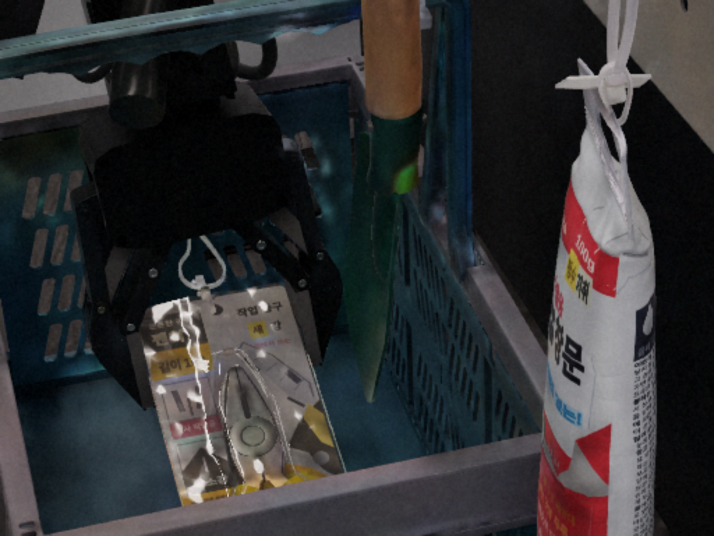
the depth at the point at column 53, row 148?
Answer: Approx. 90.4 cm
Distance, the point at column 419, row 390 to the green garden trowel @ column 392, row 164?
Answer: Approx. 27.4 cm
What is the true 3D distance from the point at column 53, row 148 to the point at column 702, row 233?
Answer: Approx. 30.3 cm
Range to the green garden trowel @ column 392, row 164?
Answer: Approx. 65.1 cm
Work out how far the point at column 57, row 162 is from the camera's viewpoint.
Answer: Approx. 90.8 cm
